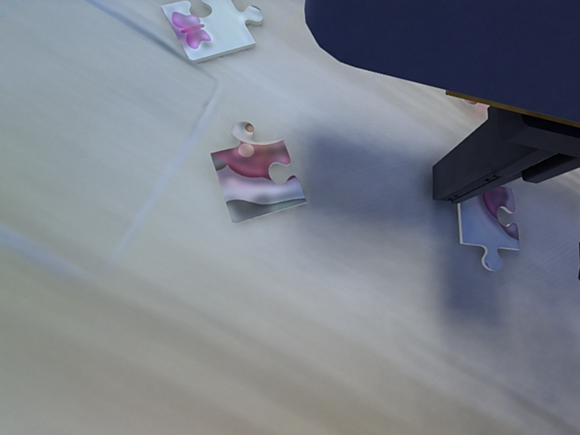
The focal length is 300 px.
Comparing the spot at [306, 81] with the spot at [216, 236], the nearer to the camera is the spot at [216, 236].
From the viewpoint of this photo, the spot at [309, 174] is 5.0 inches away.
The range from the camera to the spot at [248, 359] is 4.2 inches.
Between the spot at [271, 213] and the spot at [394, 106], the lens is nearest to the spot at [271, 213].
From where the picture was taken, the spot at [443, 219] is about 5.1 inches away.
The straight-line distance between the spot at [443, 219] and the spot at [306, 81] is 3.5 inches.
